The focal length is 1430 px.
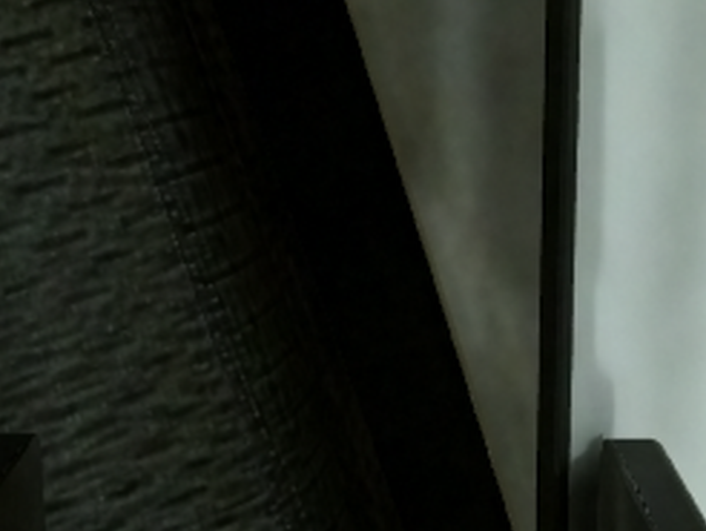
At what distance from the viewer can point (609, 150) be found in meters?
0.173

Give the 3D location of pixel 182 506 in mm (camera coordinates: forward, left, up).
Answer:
(471, 57, -80)

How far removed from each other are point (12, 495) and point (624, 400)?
0.079 m

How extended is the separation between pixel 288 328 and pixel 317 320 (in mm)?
48

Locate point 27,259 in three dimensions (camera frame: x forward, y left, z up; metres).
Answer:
(0.473, 0.107, 0.002)

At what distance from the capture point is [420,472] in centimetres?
87.2

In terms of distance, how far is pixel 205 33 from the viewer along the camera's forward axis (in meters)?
0.556

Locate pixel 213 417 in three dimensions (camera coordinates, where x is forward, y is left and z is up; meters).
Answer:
(0.472, 0.046, -0.050)

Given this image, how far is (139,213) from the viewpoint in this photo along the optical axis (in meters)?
0.471

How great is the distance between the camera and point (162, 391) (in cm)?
47.1

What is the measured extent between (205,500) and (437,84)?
167mm

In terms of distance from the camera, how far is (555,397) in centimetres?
16.2

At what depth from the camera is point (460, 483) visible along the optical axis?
869 mm

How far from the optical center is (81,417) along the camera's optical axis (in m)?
0.471

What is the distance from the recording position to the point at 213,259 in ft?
1.581
